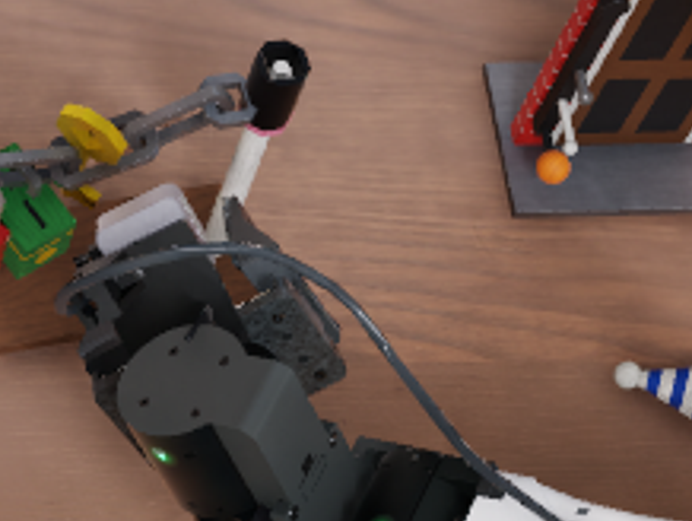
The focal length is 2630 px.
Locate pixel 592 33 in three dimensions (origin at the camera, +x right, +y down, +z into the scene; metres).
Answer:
(0.130, -0.121, 1.403)

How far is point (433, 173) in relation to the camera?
1513 mm

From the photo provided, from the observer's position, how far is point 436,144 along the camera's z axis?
1523 millimetres

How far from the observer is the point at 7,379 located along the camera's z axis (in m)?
1.393

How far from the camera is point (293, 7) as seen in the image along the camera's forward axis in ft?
5.069

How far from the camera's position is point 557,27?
1.581 meters

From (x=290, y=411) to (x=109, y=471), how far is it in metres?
0.337

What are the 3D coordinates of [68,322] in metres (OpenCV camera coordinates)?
(-0.148, 0.033, 1.404)

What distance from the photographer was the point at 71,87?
58.48 inches

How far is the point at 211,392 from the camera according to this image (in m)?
1.061

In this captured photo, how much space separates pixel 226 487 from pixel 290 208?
42.0 cm

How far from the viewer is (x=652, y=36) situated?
143.6 cm
